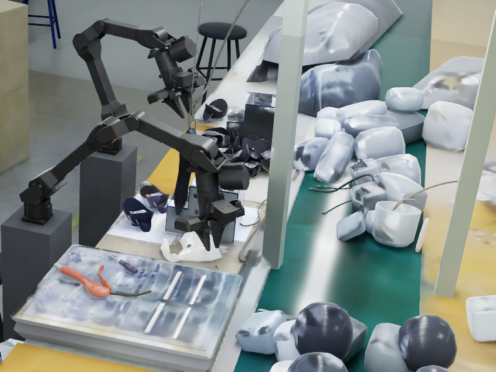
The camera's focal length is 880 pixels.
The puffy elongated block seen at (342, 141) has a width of 0.1 m.
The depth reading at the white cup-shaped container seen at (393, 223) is 2.4 m.
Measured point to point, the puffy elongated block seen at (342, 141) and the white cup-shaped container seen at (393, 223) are 0.5 m apart.
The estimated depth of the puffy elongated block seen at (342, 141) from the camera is 2.8 m.
